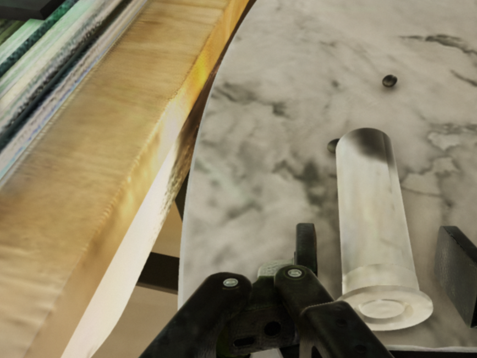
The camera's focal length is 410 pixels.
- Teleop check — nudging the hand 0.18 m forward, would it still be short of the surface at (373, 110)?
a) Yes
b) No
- b) No
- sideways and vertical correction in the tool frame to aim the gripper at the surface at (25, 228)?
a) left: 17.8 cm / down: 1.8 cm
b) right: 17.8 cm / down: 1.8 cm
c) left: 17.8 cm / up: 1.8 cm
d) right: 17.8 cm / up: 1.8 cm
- a) left: 17.8 cm / down: 1.8 cm
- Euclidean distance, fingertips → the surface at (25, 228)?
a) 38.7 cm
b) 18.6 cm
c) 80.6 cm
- b) 18.6 cm
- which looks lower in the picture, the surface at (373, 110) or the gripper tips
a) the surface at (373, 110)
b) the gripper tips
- b) the gripper tips
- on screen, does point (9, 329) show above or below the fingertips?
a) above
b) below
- b) below
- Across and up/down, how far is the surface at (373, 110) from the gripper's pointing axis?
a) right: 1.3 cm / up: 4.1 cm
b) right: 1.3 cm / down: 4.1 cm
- a) right: 1.3 cm / up: 4.1 cm
